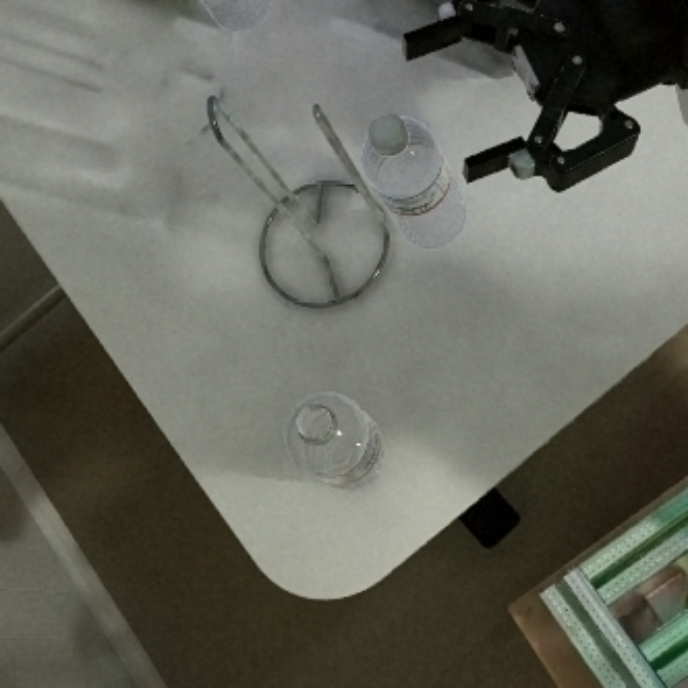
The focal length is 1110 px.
Along the viewing direction, how far away is the clear water bottle at (235, 1) in centimetres? about 104.9cm
Taking 200cm as the threshold, is the grey metal wire stand at (369, 199) beyond it from the camera? Write 1 for yes and 0 for no. 0
From where this photo was taken, how far away is point (386, 262) in centimetres? about 100.9cm
How far does the camera sit from point (193, 384) in centimetres? about 103.0cm
